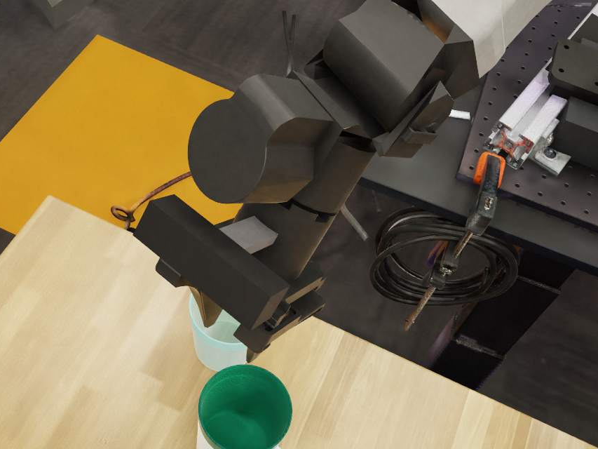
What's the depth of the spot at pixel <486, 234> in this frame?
0.83m from the camera.

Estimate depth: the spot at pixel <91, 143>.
1.76m, roughly.

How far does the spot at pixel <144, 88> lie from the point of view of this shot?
The spot at pixel <144, 88> sits about 1.88m away.

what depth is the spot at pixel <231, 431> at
Roughly 0.71m.

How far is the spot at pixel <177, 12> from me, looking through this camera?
Roughly 2.05m.

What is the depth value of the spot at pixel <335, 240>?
About 1.73m from the camera.

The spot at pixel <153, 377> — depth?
The depth is 0.73m.

